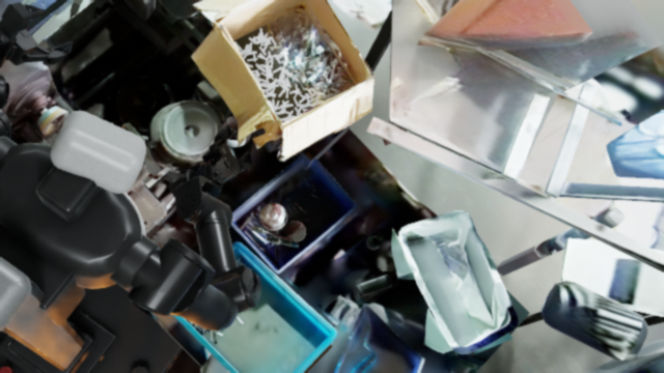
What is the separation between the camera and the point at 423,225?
8.520 feet

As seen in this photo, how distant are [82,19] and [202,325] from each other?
1.066m

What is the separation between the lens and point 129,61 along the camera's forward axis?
2.684 meters

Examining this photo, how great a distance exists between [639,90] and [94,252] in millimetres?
2434

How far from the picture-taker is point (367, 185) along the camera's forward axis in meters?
2.729

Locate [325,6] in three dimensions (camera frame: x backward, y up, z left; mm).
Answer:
(-2436, 443, 17)

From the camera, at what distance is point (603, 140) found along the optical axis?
354.1 centimetres

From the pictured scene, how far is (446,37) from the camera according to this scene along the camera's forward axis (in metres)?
2.532

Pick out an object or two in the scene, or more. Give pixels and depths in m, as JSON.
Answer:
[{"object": "open tub", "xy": [448, 278], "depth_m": 2.636}, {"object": "blue plastic bin", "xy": [324, 217], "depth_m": 2.671}, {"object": "pulley wheel", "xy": [203, 113], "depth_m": 2.594}]

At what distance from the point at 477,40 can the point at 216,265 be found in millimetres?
905

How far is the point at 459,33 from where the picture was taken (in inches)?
99.70

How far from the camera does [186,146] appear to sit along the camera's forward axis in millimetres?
2565

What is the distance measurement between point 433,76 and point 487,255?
487 millimetres

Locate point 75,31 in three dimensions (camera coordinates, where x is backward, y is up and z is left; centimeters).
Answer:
(-266.0, 41.7, 69.0)

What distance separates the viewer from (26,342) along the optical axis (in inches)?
76.00

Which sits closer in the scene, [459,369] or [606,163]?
[459,369]

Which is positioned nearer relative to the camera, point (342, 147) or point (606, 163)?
point (342, 147)

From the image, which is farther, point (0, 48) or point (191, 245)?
point (191, 245)
